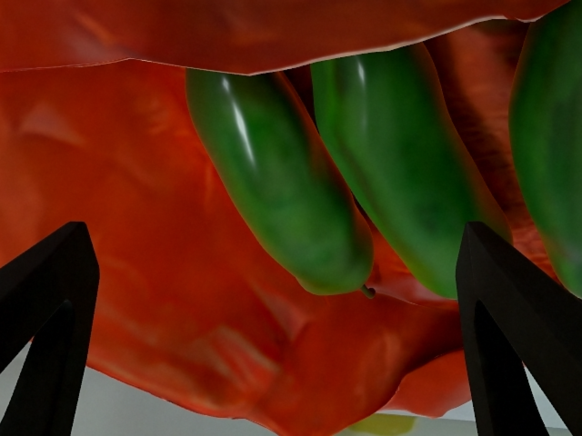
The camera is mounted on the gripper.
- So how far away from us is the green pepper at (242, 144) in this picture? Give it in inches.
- Around 7.0 inches
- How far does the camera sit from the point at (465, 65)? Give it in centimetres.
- Around 16.8 centimetres
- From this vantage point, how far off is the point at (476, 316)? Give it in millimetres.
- Around 111 millimetres
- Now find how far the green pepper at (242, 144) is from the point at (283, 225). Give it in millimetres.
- Around 35 millimetres
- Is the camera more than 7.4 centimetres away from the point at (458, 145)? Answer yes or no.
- Yes
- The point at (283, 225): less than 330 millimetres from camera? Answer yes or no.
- Yes
